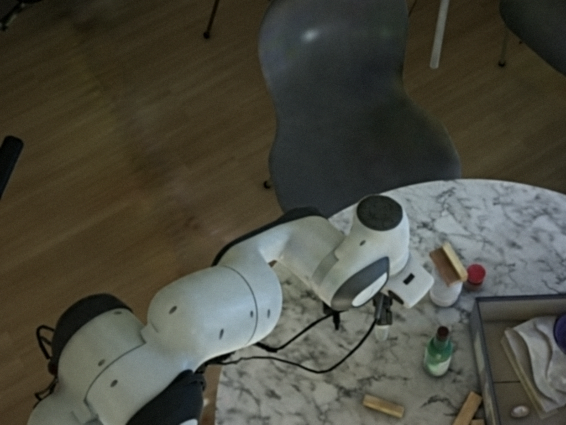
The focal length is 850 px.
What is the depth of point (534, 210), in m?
1.804
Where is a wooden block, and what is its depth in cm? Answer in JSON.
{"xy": [448, 248], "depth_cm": 159.6}
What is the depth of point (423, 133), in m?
2.306
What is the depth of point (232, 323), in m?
1.018
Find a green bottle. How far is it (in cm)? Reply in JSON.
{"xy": [443, 351], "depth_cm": 154.1}
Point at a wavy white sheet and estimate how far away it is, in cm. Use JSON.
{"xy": [539, 379], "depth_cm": 155.0}
